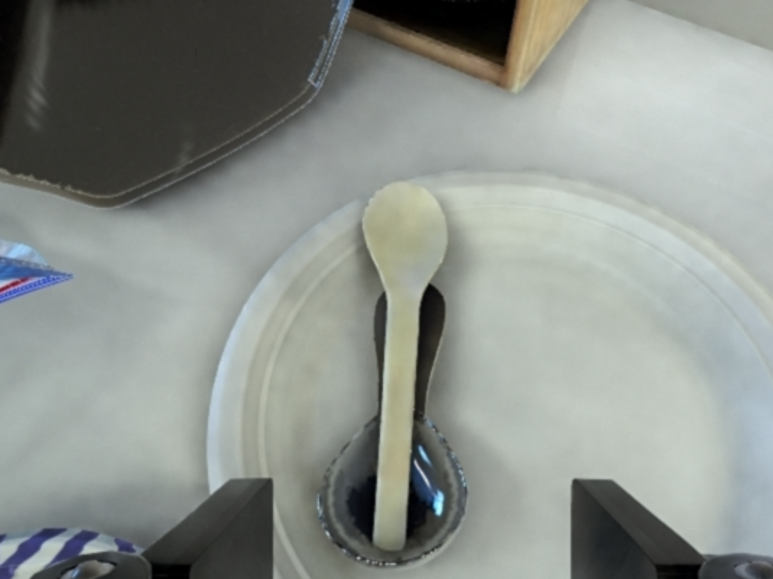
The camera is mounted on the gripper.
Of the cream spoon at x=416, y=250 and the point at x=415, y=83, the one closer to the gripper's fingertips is the cream spoon.
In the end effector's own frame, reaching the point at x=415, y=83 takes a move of 1 millimeter to the right, 168 millimeters up and 217 millimeters forward.
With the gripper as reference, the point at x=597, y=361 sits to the right.
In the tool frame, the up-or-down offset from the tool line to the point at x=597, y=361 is 21 millimeters up.
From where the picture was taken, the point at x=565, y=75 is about 327 millimeters away.
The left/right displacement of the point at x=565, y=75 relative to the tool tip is 85 millimeters to the right.
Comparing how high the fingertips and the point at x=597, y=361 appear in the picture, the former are lower.
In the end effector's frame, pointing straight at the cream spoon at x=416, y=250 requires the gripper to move up.
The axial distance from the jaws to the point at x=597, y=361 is 132 millimeters.
